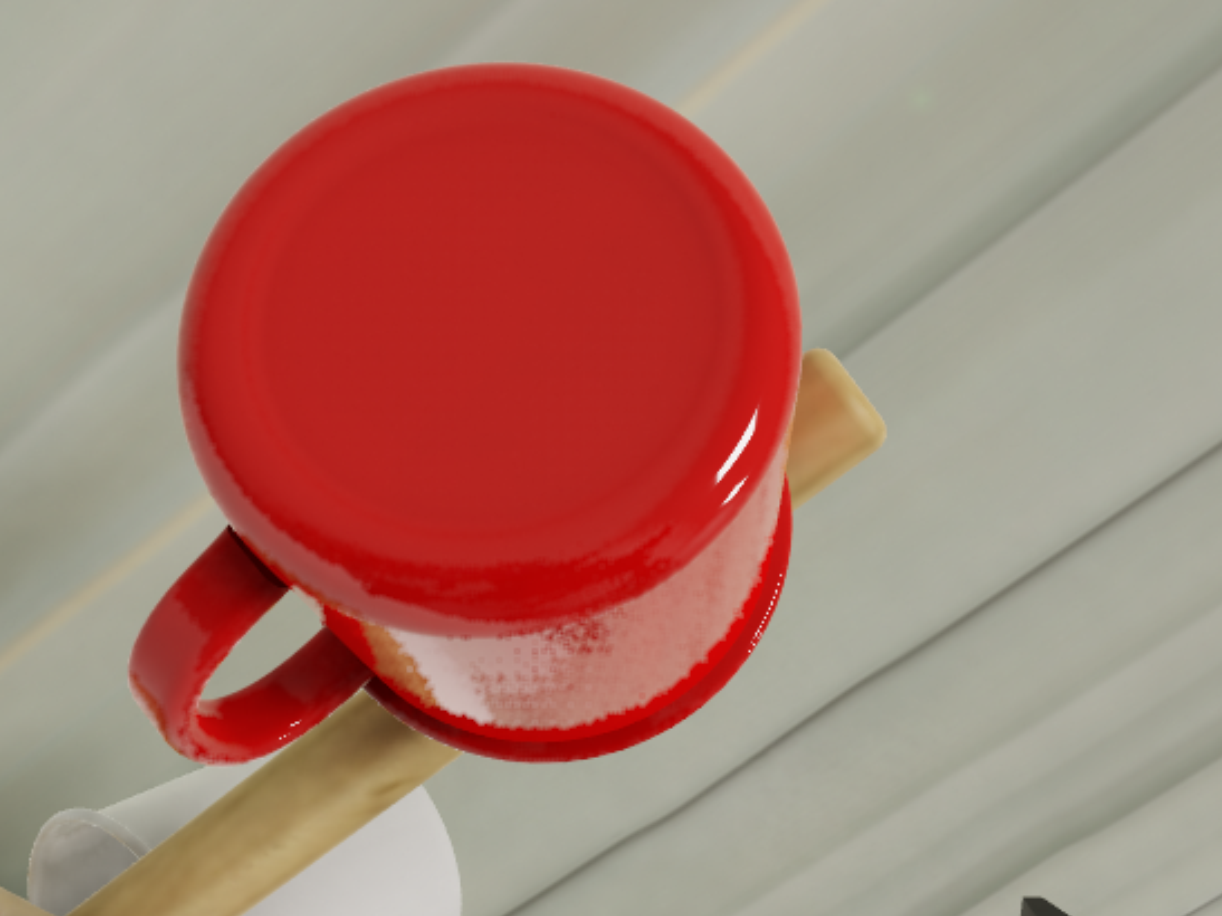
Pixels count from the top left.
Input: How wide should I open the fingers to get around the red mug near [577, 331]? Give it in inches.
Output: ~2.5 inches
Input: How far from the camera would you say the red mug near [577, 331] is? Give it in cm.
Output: ~13.9 centimeters
